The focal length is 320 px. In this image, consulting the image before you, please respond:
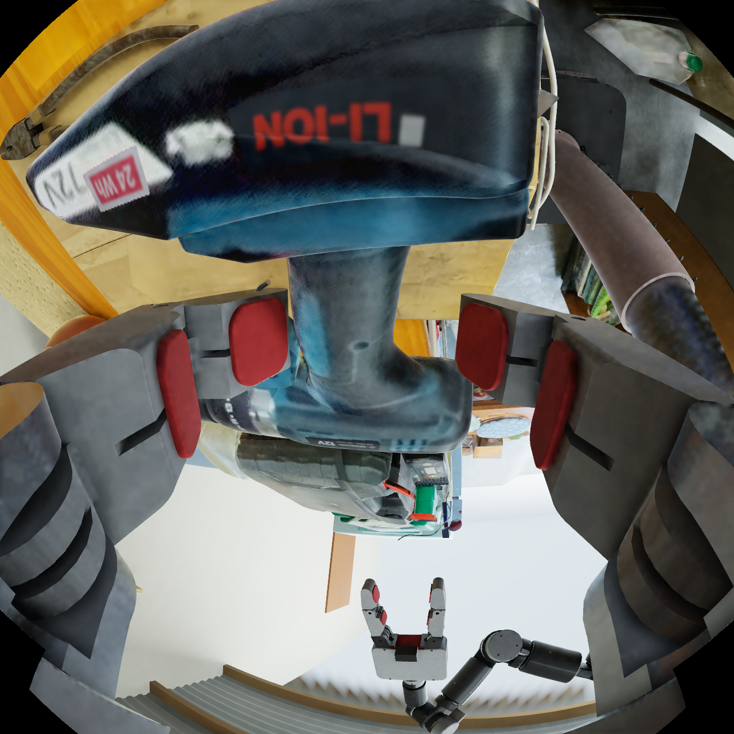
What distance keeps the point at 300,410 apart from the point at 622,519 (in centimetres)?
15.3

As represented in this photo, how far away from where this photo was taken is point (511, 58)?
0.076ft

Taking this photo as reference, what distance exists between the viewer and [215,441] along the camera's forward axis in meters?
0.501

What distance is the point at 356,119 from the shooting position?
3.3 centimetres

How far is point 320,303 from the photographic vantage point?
9.6 centimetres

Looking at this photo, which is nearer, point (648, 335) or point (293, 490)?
point (648, 335)

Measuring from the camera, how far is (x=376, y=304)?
0.099m

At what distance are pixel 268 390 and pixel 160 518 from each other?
5.800 feet

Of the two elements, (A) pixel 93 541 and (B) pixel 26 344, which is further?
(B) pixel 26 344

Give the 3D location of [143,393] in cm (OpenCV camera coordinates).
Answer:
(-4.4, 0.5, 5.3)

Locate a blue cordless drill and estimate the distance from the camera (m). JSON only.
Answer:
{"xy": [417, 149], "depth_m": 0.036}

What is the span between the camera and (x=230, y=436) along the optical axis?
510 mm

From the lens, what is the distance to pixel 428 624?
0.433m

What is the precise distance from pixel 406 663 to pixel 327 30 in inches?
29.22

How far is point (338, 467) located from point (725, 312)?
1.121 m

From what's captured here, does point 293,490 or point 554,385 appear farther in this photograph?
point 293,490

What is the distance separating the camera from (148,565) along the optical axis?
3.878ft

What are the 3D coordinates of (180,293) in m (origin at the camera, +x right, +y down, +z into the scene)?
(-0.156, -0.062, 0.234)
